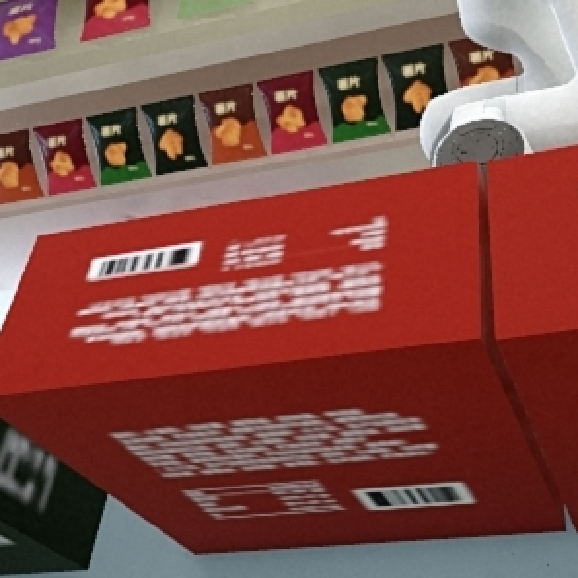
farther from viewpoint the spot at [567, 471] vs the spot at [462, 160]: The spot at [462, 160].
farther from viewpoint the spot at [563, 362] vs the red box located at [407, 423]: The red box located at [407, 423].
farther from viewpoint the spot at [501, 22] vs the spot at [347, 199]: The spot at [501, 22].
direct distance the red box located at [407, 423]–the spot at [209, 425]: 11.2 cm.
measured distance the spot at [567, 471] to the spot at [347, 199]: 20.7 cm.
distance camera to the spot at [98, 394]: 48.6 cm.
